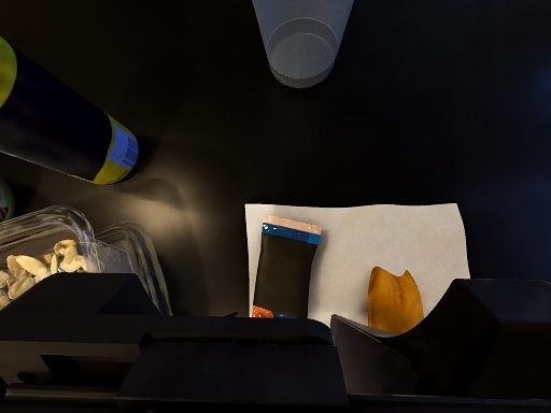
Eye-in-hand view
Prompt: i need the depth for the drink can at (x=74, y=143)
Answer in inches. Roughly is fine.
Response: 6 in

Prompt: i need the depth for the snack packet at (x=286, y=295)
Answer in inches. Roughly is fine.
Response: 7 in

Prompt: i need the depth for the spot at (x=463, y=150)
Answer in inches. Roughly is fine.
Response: 8 in

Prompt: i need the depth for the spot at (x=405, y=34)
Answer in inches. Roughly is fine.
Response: 9 in

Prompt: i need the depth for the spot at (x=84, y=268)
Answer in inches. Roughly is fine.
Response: 6 in

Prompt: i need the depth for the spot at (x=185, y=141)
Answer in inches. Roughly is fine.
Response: 9 in

